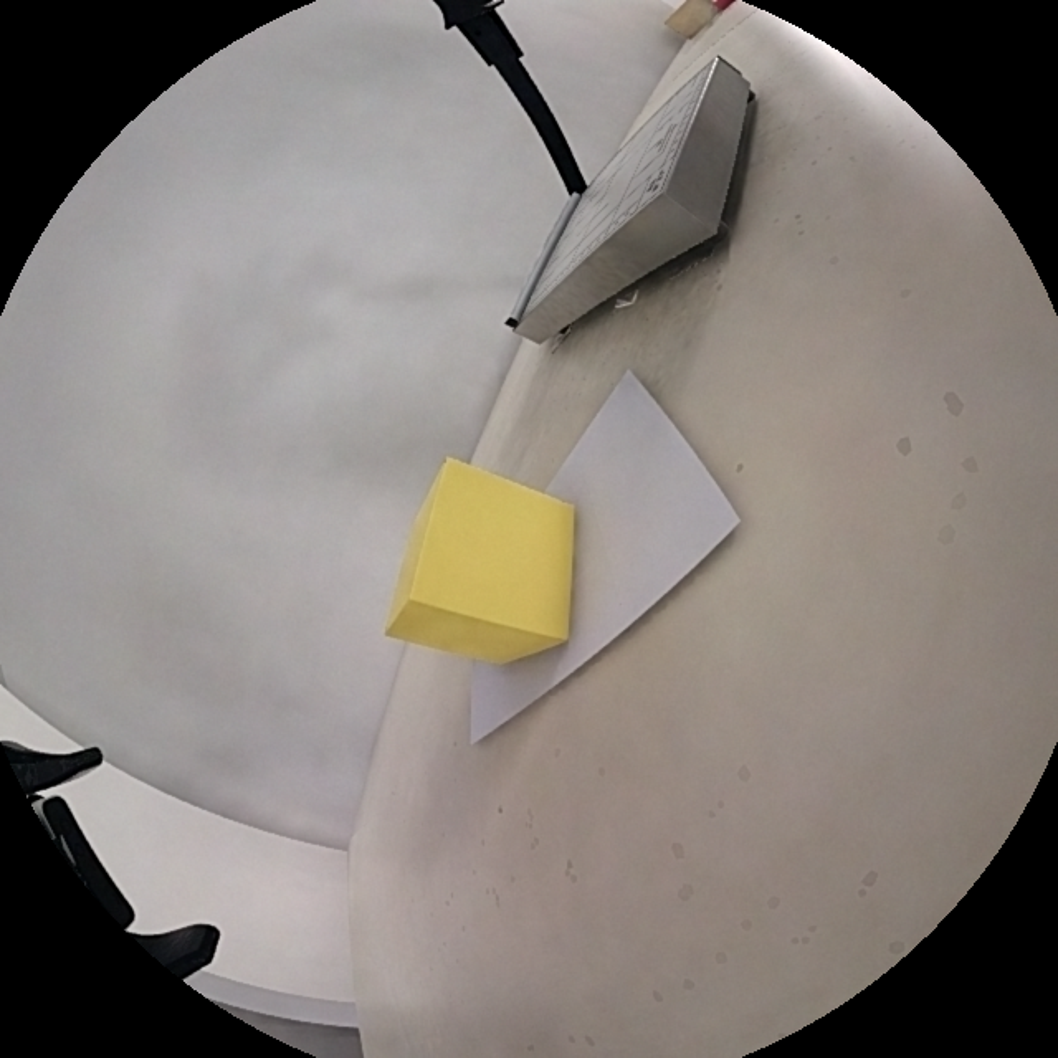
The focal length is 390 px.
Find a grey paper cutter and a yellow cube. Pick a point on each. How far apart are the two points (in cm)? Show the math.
Grey paper cutter: pixel (645, 179), depth ≈ 12.6 cm
Yellow cube: pixel (518, 592), depth ≈ 13.6 cm
Offset across the image ≈ 19.5 cm
Depth offset = 13.6 − 12.6 = 1.0 cm
Total distance = √(offset across the image² + depth offset²) = √(19.5² + 1.0²) = 19.5 cm
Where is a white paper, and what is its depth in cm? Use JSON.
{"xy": [671, 511], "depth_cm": 11.1}
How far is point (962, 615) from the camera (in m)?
0.033
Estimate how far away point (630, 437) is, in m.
0.145
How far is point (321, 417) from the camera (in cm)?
41.6
